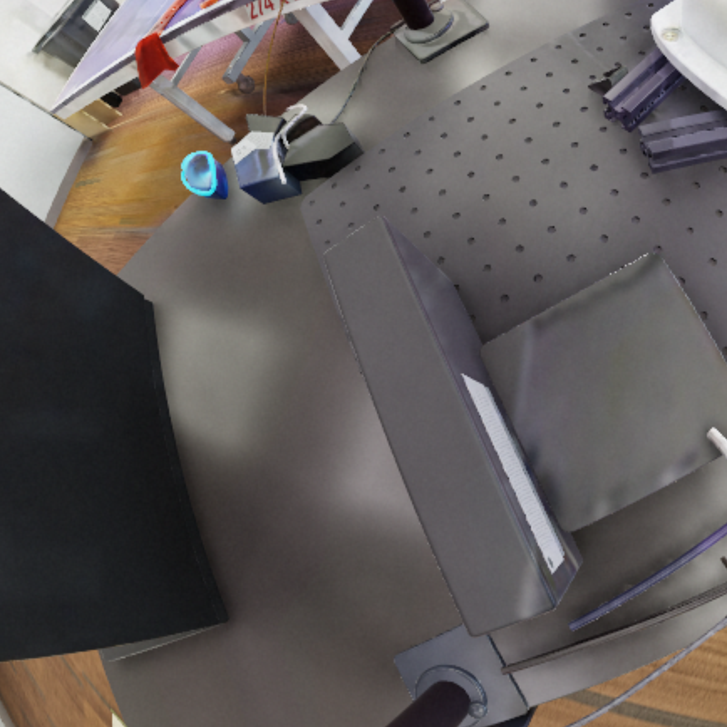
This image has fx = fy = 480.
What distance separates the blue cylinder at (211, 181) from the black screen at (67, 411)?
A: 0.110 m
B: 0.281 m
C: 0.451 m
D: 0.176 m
B
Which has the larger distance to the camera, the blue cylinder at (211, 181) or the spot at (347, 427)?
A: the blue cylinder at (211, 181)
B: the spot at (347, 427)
A
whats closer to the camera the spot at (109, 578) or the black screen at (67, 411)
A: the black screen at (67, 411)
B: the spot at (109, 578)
B
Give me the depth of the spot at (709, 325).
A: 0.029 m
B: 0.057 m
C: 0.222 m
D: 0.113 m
C
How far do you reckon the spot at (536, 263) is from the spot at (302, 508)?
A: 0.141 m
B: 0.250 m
B
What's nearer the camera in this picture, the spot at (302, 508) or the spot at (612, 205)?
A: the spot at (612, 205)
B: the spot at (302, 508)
A
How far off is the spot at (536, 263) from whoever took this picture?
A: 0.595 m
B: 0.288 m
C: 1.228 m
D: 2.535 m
B
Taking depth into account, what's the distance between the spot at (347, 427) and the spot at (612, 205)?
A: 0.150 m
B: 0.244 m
B
